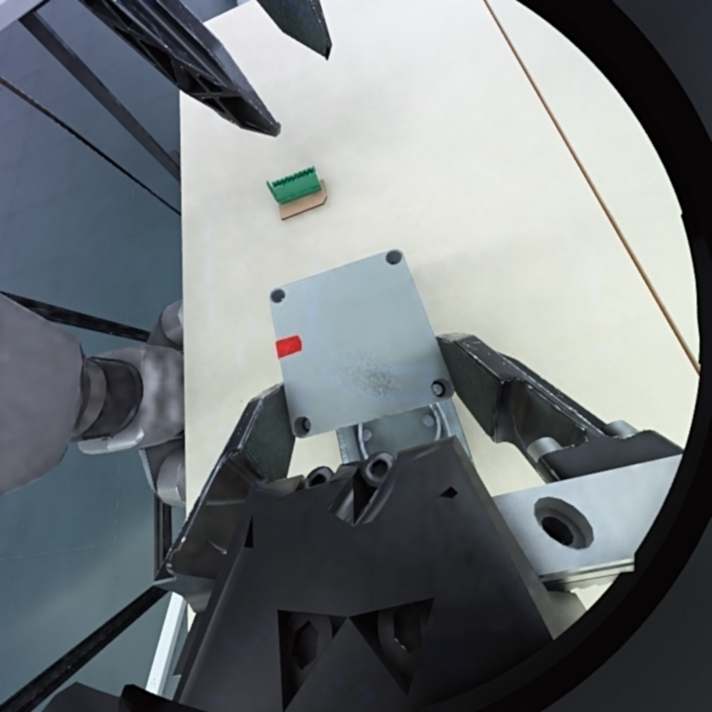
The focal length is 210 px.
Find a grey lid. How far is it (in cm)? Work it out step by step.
Position in the image: (368, 341)
Edges: (335, 268), (375, 418)
Size in pixels = sqrt((375 - 335)^2 + (418 - 268)^2) = 155 px
Physical size: about 7.7 cm
Depth = focal length * physical size / size in pixels = 210 * 7.7 / 155 = 10.4 cm
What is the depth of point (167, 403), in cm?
27.0
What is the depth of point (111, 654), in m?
0.910
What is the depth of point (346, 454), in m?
0.131
